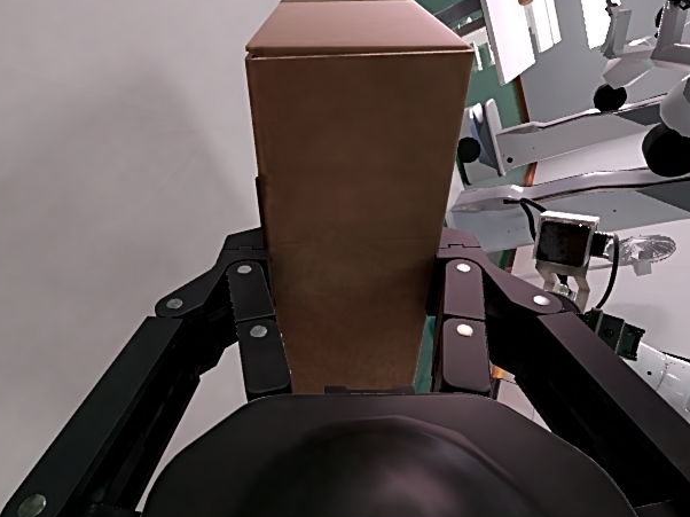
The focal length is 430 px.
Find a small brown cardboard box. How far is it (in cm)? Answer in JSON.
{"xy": [334, 244], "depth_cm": 12.8}
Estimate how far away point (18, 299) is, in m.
0.270
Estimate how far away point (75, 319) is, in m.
0.296
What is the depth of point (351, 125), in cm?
10.6
